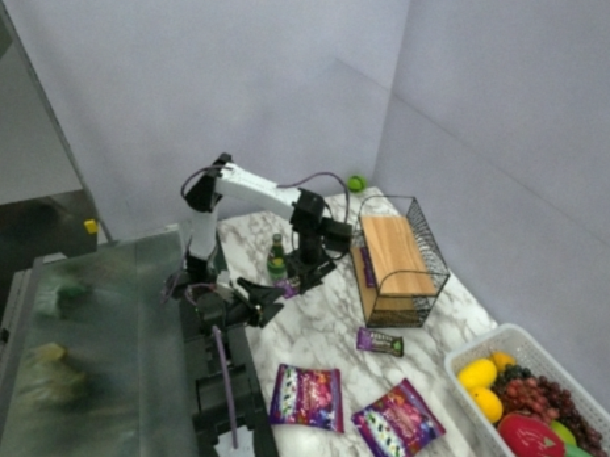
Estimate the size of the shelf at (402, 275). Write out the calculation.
Actual size ≈ 33.2 cm
Endpoints: (390, 216), (413, 328)
Size in the image = √((413 − 390)² + (328 − 216)²) = 114 px
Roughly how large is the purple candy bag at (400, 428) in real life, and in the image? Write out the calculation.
Actual size ≈ 16.6 cm
Endpoints: (370, 450), (428, 409)
Size in the image = √((428 − 370)² + (450 − 409)²) = 71 px
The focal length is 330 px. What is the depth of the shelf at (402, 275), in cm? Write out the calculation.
Distance = focal length × actual size / size in the image = 330 × 33.2 / 114 = 96.1 cm
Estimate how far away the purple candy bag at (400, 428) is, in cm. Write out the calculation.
Distance = focal length × actual size / size in the image = 330 × 16.6 / 71 = 77.2 cm
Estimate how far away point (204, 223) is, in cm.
82.1
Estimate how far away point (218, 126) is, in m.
1.06
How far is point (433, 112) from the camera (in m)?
1.05
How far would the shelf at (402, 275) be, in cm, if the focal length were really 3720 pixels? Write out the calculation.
Distance = focal length × actual size / size in the image = 3720 × 33.2 / 114 = 1083.4 cm
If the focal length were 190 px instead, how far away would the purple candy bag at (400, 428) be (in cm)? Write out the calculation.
Distance = focal length × actual size / size in the image = 190 × 16.6 / 71 = 44.4 cm
